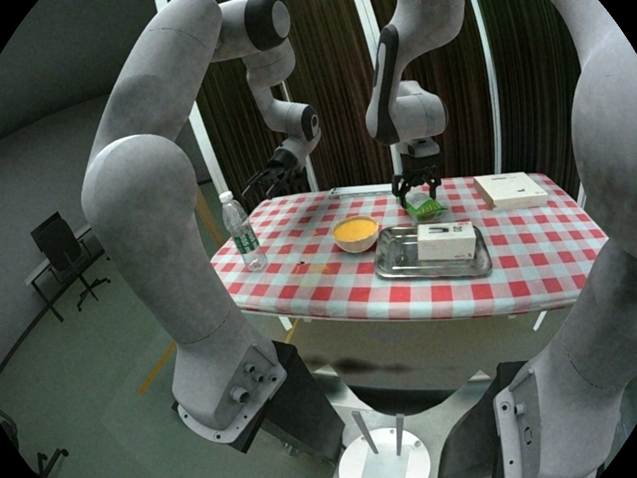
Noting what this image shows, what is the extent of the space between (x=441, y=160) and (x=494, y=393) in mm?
505

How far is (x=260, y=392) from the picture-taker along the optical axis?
0.336m

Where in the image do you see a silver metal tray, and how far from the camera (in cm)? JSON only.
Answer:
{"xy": [386, 247], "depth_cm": 58.2}

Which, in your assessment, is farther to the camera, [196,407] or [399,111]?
[399,111]

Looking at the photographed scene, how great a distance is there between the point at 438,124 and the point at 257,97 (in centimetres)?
45.9

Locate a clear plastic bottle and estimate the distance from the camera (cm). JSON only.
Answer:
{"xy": [247, 249], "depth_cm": 60.8}

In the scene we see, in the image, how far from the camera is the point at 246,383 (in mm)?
323

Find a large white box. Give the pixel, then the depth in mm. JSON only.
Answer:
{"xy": [502, 187], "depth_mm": 603}

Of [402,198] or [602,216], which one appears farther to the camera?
[402,198]

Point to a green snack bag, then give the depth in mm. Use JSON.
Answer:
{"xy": [422, 205], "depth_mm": 633}

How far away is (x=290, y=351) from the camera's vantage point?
39.8cm

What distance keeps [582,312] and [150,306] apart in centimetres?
43.8

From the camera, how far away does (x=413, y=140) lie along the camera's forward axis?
545mm

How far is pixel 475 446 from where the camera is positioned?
0.291 meters

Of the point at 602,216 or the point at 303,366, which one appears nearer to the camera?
the point at 602,216

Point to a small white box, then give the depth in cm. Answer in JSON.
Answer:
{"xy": [429, 243], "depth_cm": 48.6}

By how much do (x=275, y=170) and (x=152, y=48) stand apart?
1.647 feet

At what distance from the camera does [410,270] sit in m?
0.502

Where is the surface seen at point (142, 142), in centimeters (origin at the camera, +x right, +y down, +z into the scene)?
(-13.3, -7.3, 15.0)

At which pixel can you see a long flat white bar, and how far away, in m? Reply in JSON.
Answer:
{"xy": [367, 190], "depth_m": 0.859}

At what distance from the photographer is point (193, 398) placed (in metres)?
0.275

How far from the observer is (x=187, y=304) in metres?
0.258

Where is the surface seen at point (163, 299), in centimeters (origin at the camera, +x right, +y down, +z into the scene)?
(-17.1, 6.6, 23.8)
